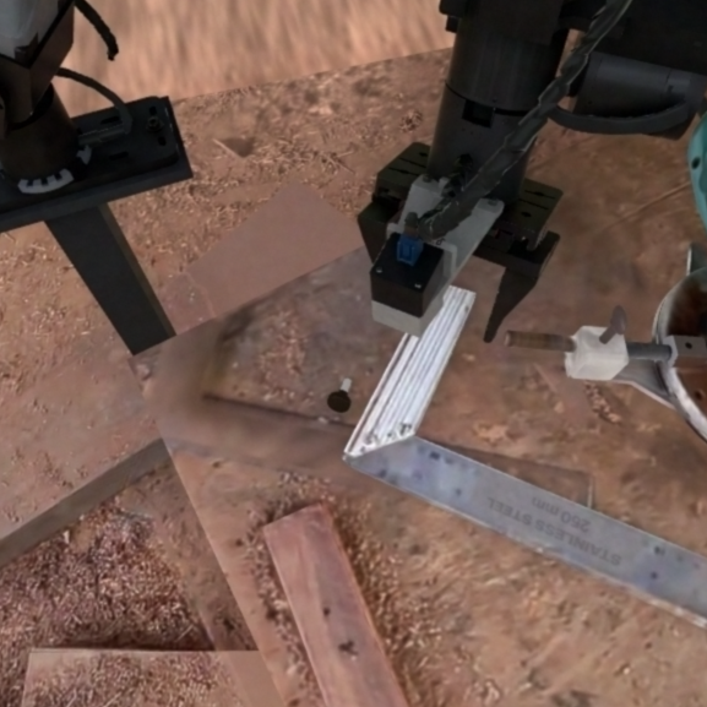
Seen from the camera, which is farther off, the spot at pixel (646, 10) or the steel try square at (370, 446)? -> The steel try square at (370, 446) is further.
Tell me whether the spot at pixel (60, 213) is closer to the camera than the spot at pixel (662, 378). -> No
Which is closer to the camera if you compare the spot at pixel (207, 668) and the spot at pixel (143, 136)? -> It's the spot at pixel (143, 136).
From where this photo was taken, how far away is the spot at pixel (446, 130)? -> Estimated at 42.0 cm.
Guess how far the spot at pixel (412, 245) is from the lens. -> 37.0 cm.
How far from the spot at pixel (646, 10) is the spot at pixel (207, 668)? -> Best guess: 104.2 cm.
